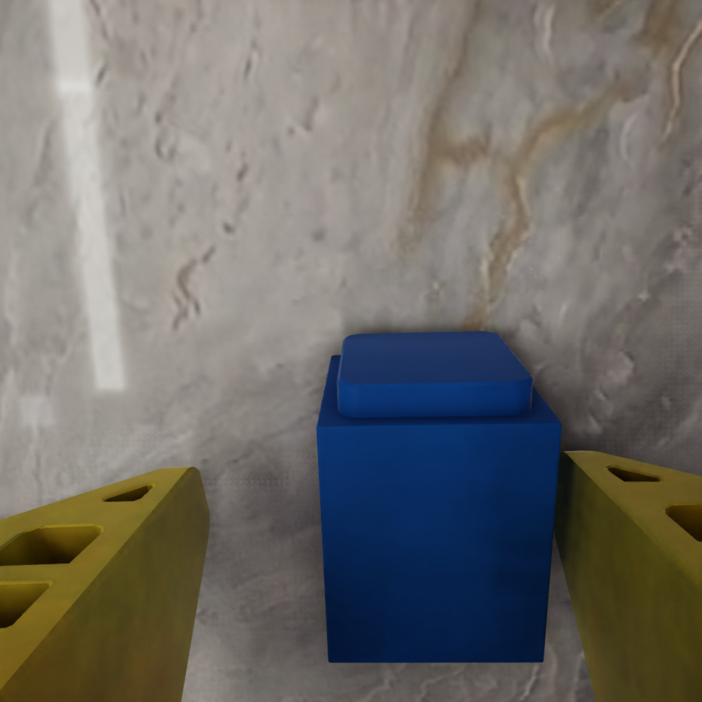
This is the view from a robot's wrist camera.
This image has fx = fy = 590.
<question>depth from camera for the small blue block near (x=437, y=533)</question>
<answer>Approx. 8.1 cm</answer>
<question>In this picture, how far from the camera is the spot at (x=72, y=18)?</question>
<answer>Approx. 9.3 cm</answer>
<question>Along the viewing direction, how far away is the spot at (x=436, y=310)?</question>
<answer>Approx. 10.5 cm</answer>
<question>What's the z-distance of the spot at (x=249, y=275) from the camera?</question>
<answer>Approx. 10.4 cm</answer>
<question>Tell me how far into the scene the spot at (x=447, y=437) sits, measured from the camera.</question>
<answer>Approx. 7.7 cm</answer>
<question>how about the spot at (x=352, y=105), is it farther than 22 cm from the camera
Write 1 for yes and 0 for no.</question>
<answer>0</answer>
<question>Along the viewing direction, how far away is the spot at (x=195, y=70)?</question>
<answer>Approx. 9.5 cm</answer>
